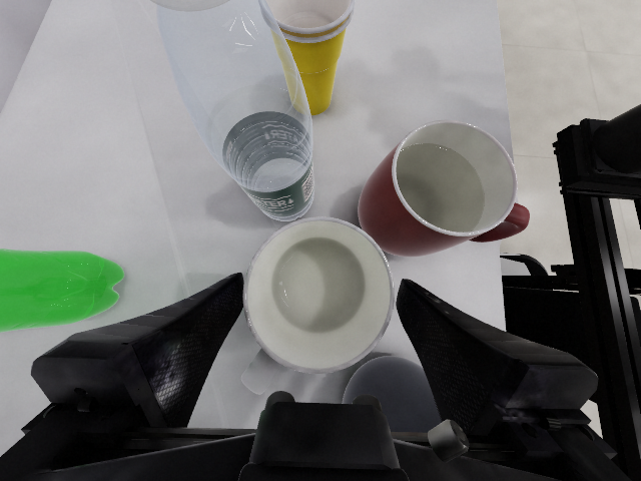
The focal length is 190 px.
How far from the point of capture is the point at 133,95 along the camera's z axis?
0.224 metres

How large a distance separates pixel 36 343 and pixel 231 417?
198 mm

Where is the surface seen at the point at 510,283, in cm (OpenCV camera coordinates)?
(72.0, 16.2, 70.7)

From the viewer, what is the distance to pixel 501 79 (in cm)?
23.7

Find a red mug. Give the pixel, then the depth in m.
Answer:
[432, 179], 0.143 m

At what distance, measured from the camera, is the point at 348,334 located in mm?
137

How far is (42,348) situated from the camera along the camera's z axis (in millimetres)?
174

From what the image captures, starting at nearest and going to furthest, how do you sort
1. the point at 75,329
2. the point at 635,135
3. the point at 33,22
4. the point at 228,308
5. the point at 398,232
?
the point at 228,308, the point at 398,232, the point at 75,329, the point at 635,135, the point at 33,22

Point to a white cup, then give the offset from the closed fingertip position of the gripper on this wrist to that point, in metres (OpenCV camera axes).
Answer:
(315,267), offset (-0.005, -0.005, 0.065)

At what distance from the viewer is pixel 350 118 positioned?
0.223 m

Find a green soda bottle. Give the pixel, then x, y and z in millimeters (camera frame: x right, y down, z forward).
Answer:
(62, 292), at (-188, 38, 136)

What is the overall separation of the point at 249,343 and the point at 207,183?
17.3cm

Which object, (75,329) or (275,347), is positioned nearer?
(275,347)

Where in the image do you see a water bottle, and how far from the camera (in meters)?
(236, 115), 0.070 meters

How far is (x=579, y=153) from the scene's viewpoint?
24.7 centimetres

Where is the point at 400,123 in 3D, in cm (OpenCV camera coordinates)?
(9.5, -14.0, 22.3)

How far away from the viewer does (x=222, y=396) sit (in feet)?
0.557

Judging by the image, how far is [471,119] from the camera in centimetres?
22.6

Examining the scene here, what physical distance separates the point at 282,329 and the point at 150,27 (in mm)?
407

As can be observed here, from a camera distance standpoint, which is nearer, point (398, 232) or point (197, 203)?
point (398, 232)

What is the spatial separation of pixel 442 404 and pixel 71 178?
37.3 centimetres
